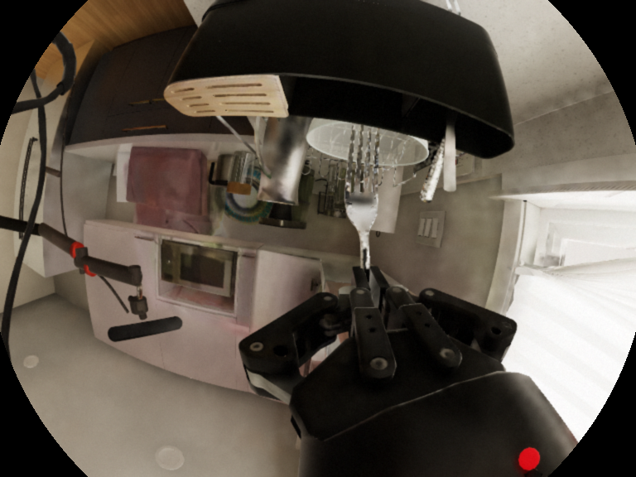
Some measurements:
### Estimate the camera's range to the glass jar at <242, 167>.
About 976mm

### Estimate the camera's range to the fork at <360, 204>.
About 163mm

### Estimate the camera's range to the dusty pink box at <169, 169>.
About 950mm

